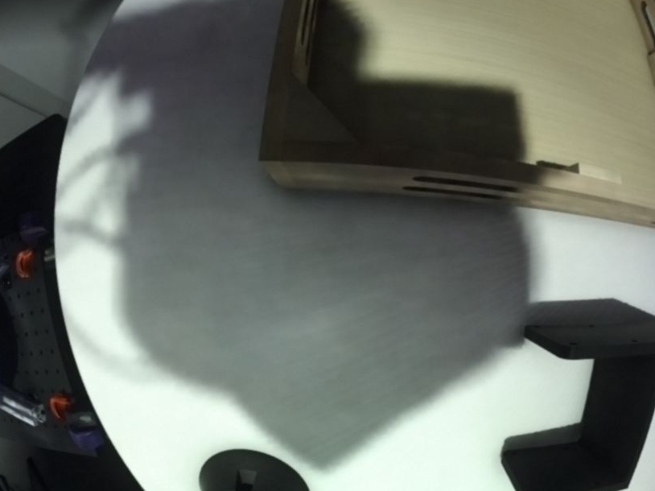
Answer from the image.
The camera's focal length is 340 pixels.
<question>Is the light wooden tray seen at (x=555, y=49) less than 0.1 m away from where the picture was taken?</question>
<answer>No.</answer>
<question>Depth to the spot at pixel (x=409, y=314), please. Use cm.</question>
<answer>I'd say 17 cm.</answer>
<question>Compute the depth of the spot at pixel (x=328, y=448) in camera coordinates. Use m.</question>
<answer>Approximately 0.17 m.</answer>
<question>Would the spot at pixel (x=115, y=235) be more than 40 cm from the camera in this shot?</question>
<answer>No.</answer>
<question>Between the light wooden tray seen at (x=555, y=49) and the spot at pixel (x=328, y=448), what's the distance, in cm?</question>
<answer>Best guess: 30 cm.</answer>
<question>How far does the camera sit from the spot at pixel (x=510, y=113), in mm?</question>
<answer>Approximately 170 mm.</answer>
